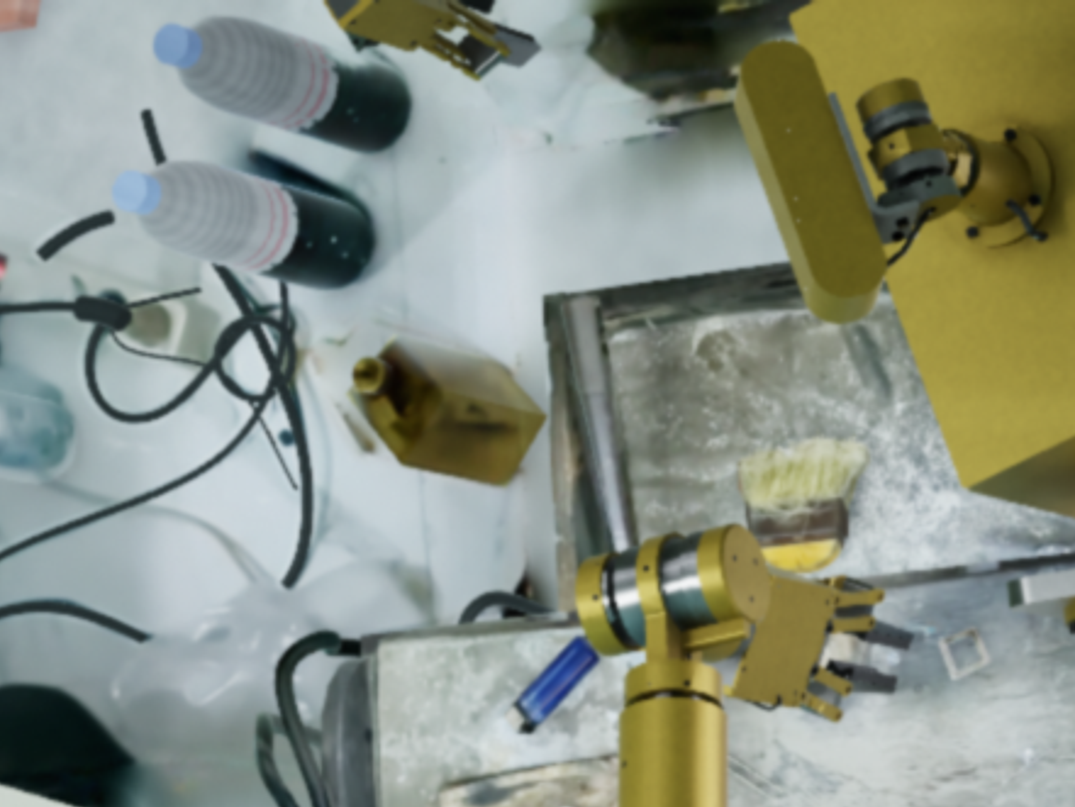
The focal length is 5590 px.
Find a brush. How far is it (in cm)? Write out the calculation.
Pixel: (810, 535)
Edges: (798, 444), (824, 567)
Span in pixels = √((824 - 798)² + (567 - 444)²) = 126 px
True span ≈ 9.1 cm
Depth = focal length × true span / span in pixels = 5590 × 9.1 / 126 = 403.7 cm
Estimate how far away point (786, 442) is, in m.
3.942
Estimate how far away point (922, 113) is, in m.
3.075
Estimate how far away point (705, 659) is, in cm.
351.2
